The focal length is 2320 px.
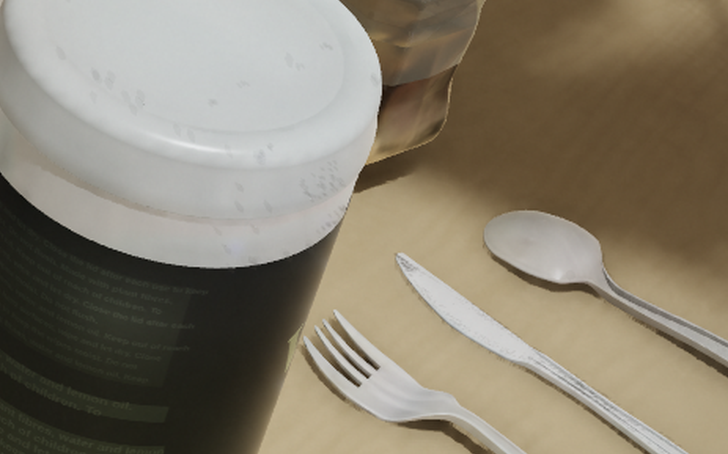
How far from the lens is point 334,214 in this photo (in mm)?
497

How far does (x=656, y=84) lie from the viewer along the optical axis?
0.931 m

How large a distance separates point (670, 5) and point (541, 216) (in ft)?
0.625

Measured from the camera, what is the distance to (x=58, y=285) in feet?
1.597

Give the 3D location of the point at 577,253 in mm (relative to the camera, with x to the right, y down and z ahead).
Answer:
(74, 9, 811)

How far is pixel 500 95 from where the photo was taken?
894 millimetres

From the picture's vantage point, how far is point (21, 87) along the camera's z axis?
472 millimetres

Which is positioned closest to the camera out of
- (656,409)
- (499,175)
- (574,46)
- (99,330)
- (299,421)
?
(99,330)

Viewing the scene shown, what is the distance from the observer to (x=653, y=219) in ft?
2.822

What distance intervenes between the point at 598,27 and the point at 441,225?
6.57 inches

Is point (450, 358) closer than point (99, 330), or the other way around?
point (99, 330)

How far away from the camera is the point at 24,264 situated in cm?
48.9

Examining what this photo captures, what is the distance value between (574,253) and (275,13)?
1.058ft

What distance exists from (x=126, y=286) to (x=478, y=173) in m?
0.382

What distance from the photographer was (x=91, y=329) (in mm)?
491

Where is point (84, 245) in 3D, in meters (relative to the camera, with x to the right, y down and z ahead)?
(-0.058, 0.004, 0.478)

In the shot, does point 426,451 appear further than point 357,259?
No
